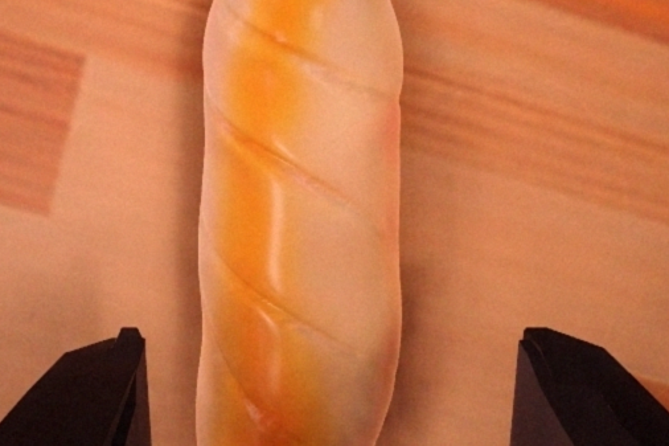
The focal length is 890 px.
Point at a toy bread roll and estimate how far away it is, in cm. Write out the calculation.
Position in the image: (315, 322)
Opposite edges: (202, 182), (399, 185)
Size in pixels = sqrt((399 - 202)^2 + (185 - 182)^2) = 197 px
True size ≈ 3.0 cm
Depth = focal length * true size / size in pixels = 890 * 3.0 / 197 = 13.6 cm
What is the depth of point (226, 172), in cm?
12.9
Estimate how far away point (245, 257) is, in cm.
13.1
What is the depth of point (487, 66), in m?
0.15
